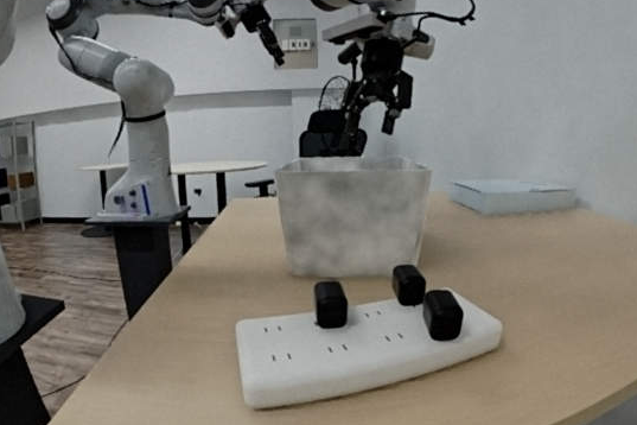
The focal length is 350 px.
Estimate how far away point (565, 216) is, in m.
0.68
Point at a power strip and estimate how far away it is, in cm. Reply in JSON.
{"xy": [323, 357], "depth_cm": 24.1}
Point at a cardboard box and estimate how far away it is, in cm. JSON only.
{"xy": [503, 190], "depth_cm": 77.8}
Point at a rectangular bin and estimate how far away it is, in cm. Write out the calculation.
Location: (333, 204)
Endpoints: (279, 217), (425, 217)
Apparent span = 425 - 279 = 146 px
Physical span ≈ 19.9 cm
Distance = focal length * physical span / apparent span = 350 * 19.9 / 146 = 47.7 cm
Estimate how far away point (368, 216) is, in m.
0.45
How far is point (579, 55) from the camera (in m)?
0.70
